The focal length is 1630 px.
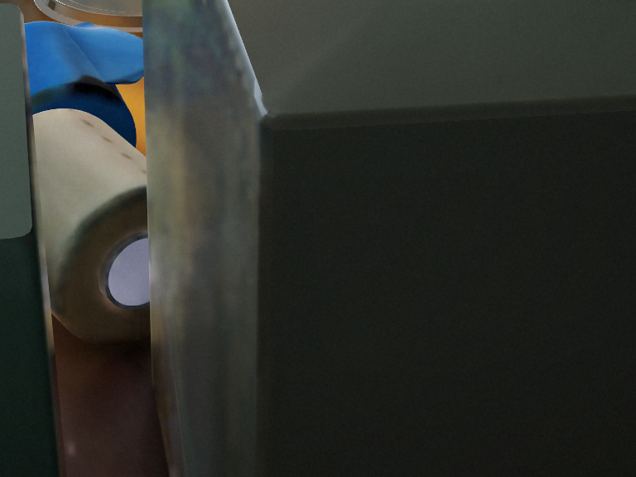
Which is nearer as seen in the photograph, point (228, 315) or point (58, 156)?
point (228, 315)

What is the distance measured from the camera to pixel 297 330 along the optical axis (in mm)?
266

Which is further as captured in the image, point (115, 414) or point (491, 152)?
point (115, 414)

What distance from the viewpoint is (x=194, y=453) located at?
388 mm

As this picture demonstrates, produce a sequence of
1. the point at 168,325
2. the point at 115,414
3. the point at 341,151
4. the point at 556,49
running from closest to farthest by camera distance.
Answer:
the point at 341,151 → the point at 556,49 → the point at 168,325 → the point at 115,414

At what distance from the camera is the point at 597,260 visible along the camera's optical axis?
0.883 feet

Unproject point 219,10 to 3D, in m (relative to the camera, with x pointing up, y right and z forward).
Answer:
(0.040, -0.017, 0.285)

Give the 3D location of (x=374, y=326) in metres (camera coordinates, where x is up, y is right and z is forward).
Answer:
(-0.015, 0.009, 0.268)

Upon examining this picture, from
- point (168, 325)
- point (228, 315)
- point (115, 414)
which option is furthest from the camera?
point (115, 414)

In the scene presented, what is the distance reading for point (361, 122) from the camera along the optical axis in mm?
248

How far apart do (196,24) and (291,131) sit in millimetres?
80

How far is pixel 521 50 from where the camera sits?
0.883ft

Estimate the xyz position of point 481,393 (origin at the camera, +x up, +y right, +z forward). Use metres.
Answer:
(-0.027, 0.028, 0.279)

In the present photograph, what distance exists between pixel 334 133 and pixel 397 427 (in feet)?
0.194

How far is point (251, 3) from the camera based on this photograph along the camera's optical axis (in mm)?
283

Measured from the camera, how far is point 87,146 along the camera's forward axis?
0.518 meters

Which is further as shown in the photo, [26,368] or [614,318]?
[26,368]

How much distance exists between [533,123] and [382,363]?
49mm

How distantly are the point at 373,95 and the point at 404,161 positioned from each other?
0.011m

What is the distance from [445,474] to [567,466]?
0.023 m

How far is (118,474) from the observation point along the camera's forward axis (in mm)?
469

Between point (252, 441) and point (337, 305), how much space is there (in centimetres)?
3.3

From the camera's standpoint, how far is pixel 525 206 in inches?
10.28
